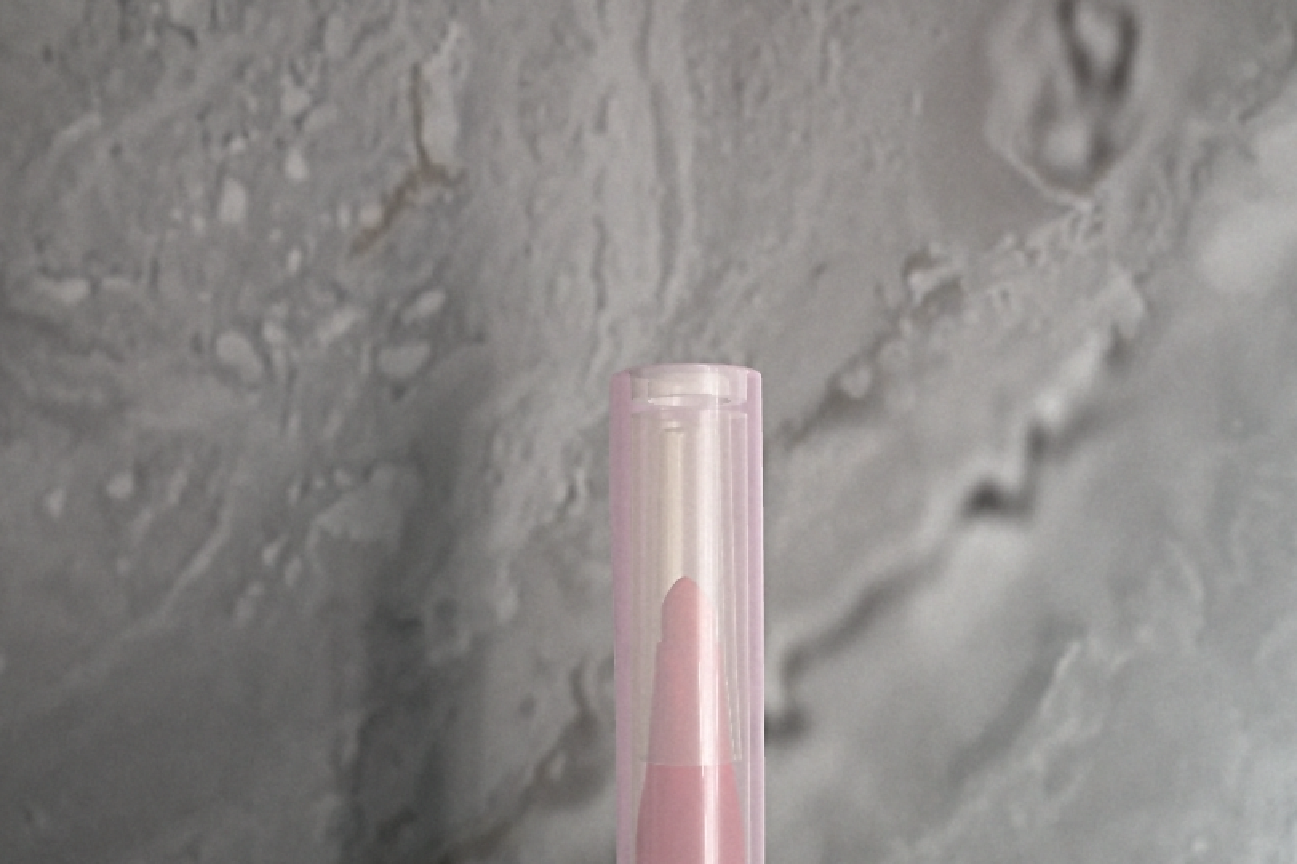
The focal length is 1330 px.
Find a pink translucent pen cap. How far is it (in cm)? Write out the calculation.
Location: (698, 434)
Edge pixels: (614, 672), (764, 671)
Size in the image = sqrt((764 - 614)**2 + (672 - 671)**2) = 150 px
True size ~ 1.0 cm
Depth = focal length * true size / size in the image = 1330 * 1.0 / 150 = 8.9 cm
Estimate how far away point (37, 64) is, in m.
0.137
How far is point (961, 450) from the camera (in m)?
0.138
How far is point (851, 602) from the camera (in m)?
0.137
